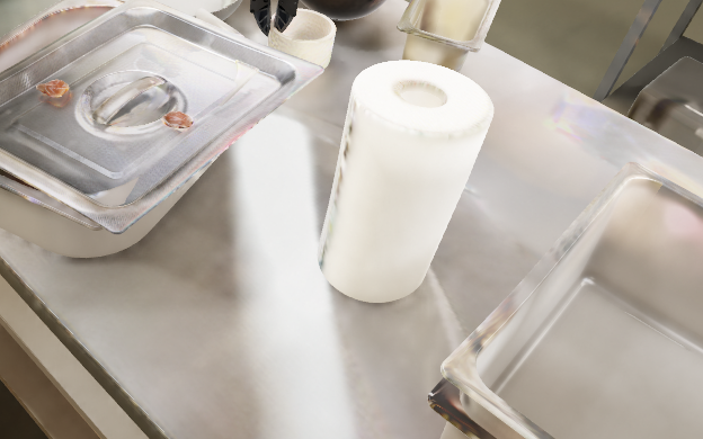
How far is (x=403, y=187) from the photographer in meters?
0.560

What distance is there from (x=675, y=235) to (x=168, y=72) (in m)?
0.518

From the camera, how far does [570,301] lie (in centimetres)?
66.9

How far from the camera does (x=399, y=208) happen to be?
1.887 feet

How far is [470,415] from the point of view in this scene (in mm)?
458

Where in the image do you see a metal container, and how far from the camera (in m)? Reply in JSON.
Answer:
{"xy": [455, 28], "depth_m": 1.010}

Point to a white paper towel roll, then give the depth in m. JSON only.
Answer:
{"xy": [393, 239], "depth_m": 0.599}

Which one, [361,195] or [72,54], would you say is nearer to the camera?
[361,195]

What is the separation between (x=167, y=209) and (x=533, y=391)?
15.57 inches

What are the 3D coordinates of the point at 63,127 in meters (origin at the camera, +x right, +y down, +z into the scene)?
(-0.277, -0.089, 0.615)

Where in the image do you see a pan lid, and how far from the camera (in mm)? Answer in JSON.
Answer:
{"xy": [109, 100], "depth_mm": 642}

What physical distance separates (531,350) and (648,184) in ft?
0.592

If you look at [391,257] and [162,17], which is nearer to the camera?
[391,257]

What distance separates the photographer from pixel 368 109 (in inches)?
21.21

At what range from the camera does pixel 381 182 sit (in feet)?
1.842

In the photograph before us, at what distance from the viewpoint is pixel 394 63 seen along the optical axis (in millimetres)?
601

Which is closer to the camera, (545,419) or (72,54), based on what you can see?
(545,419)

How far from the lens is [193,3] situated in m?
1.000

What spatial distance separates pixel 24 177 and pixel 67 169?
0.043 m

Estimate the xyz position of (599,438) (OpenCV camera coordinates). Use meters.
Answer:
(0.204, 0.182, 0.562)
